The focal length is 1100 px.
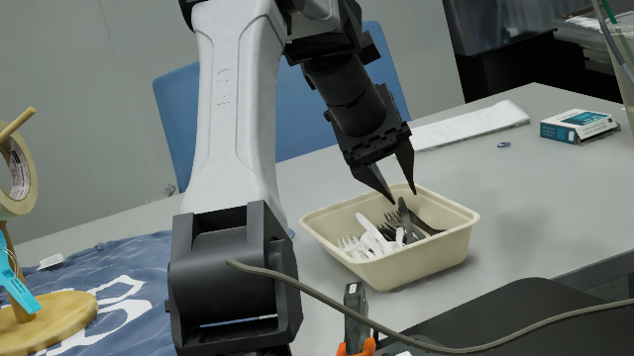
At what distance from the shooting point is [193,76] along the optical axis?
205.4 centimetres

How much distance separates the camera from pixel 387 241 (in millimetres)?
1225

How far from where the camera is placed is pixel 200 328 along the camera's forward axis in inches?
29.72

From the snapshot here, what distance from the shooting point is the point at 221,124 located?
78.6 centimetres

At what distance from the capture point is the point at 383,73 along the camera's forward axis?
202.4 centimetres

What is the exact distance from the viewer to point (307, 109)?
2.05 m

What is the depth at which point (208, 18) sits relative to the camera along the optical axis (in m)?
0.85

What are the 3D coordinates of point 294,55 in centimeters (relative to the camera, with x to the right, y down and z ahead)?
(-2.4, -12.9, 116.3)

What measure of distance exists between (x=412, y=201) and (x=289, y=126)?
0.76 metres

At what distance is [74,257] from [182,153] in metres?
0.55

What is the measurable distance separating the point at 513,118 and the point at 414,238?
52.1cm

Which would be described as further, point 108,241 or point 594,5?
point 108,241

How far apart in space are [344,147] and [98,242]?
489mm

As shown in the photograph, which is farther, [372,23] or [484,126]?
[372,23]

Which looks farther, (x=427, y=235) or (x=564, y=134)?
(x=564, y=134)

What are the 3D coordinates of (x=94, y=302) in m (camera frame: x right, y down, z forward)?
(-0.264, 0.147, 1.307)

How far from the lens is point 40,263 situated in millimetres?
1519
